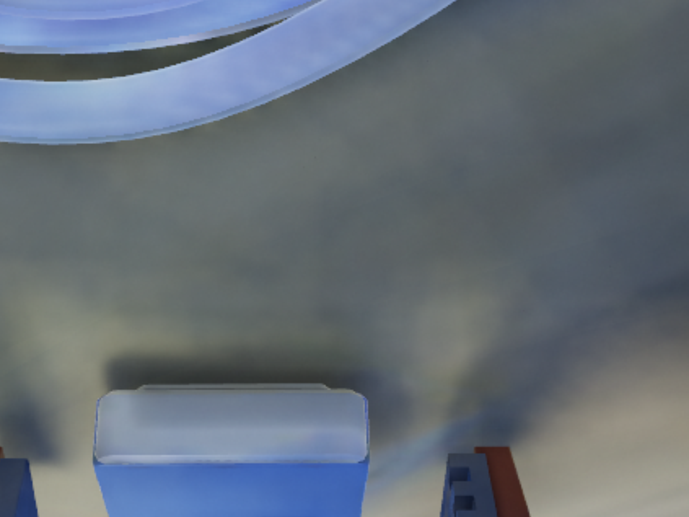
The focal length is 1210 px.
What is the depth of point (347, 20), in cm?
6.7
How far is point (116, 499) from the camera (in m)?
0.13
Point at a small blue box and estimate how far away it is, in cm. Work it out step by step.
Pixel: (276, 455)
Endpoints: (99, 486), (366, 486)
Size in the image = 366 - 99 = 267 px
Physical size ≈ 2.8 cm
Distance = focal length · physical size / size in the image = 1210 · 2.8 / 267 = 12.7 cm
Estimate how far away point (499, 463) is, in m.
0.13
